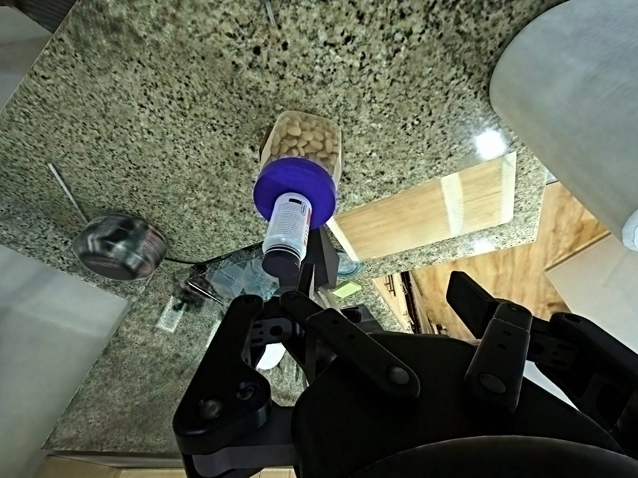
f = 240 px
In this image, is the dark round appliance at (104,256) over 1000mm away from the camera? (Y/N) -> N
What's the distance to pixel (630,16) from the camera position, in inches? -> It's roughly 8.3in from the lens.
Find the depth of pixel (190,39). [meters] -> Pixel (190,39) sits about 0.338m away.
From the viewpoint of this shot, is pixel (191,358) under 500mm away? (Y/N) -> N
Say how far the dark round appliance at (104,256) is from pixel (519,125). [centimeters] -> Best guess: 81.0cm.
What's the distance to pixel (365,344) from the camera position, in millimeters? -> About 77mm.
